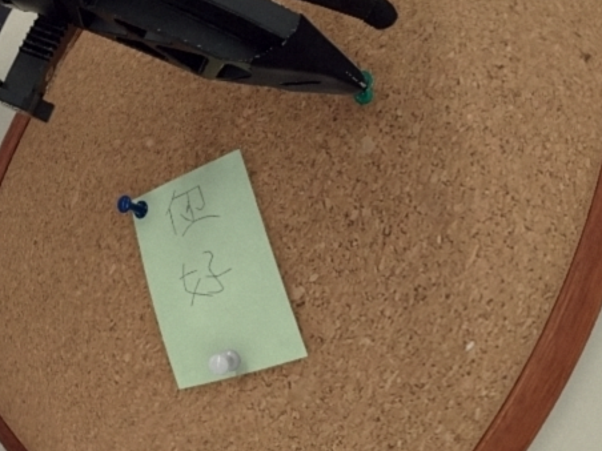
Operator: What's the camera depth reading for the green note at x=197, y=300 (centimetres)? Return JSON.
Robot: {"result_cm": 12.6}
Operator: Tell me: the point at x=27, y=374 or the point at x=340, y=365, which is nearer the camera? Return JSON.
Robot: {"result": "point at x=340, y=365"}
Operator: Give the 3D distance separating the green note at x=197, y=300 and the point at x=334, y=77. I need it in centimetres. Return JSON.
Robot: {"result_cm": 8.8}
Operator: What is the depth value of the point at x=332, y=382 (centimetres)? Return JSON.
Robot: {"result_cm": 11.4}
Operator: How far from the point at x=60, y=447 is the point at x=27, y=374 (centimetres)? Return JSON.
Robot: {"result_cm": 4.1}
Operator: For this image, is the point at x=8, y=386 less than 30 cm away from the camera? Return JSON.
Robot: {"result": true}
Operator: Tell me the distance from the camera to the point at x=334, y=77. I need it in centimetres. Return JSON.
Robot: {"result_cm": 8.2}
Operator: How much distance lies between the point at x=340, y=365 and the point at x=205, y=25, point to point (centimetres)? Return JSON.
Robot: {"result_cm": 10.4}
